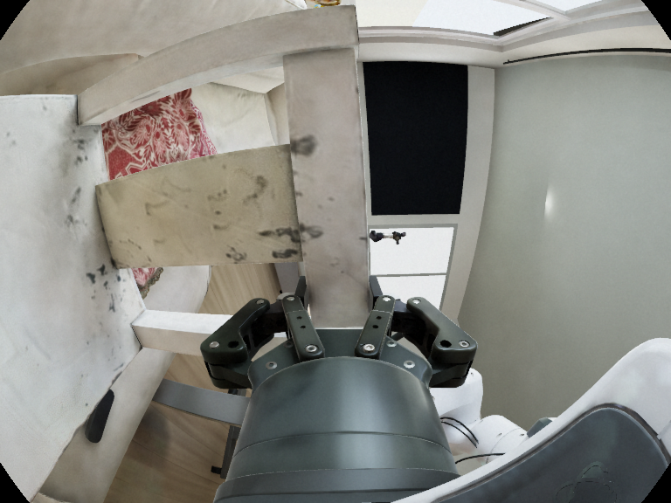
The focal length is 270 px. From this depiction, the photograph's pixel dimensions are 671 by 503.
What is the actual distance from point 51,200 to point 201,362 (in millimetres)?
1415

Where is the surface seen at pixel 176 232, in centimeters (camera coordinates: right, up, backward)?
(-12.6, 1.5, -19.1)

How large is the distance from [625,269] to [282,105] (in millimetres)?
2216

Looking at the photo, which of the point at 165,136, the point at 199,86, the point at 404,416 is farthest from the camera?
the point at 199,86

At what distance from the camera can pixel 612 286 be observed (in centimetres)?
103.7

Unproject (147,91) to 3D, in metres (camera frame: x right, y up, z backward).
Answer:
(-0.135, 0.115, -0.139)

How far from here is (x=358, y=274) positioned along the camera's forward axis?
18.9 centimetres

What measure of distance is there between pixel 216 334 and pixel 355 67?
0.559ft

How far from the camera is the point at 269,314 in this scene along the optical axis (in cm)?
16.0

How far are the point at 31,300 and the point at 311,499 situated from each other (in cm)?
22.9

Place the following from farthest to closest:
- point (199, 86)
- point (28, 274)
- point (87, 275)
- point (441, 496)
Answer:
point (199, 86) → point (87, 275) → point (28, 274) → point (441, 496)

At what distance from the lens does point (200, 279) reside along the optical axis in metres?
0.695

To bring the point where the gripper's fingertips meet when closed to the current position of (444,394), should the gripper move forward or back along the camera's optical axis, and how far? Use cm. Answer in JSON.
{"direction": "forward", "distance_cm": 31.9}

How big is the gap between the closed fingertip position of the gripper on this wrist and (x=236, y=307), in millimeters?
1713

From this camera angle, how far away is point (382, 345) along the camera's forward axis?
11.9cm

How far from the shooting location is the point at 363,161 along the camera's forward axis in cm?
16.0

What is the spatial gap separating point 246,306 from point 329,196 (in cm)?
8.5

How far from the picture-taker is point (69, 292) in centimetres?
14.7

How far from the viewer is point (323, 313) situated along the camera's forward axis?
20.2 cm

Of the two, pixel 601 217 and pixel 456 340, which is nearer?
pixel 456 340

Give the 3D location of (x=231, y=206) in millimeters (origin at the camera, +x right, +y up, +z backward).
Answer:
(-74, 32, -182)

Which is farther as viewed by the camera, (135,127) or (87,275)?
(135,127)

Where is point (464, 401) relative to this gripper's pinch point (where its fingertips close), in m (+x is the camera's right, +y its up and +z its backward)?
(0.291, -0.313, -0.291)

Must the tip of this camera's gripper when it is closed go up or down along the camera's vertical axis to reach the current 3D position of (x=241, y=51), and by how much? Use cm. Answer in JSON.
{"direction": "up", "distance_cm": 15.1}

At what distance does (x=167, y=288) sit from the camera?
56.2 cm

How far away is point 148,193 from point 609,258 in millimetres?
2049

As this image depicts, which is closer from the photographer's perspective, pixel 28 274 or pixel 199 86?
pixel 28 274
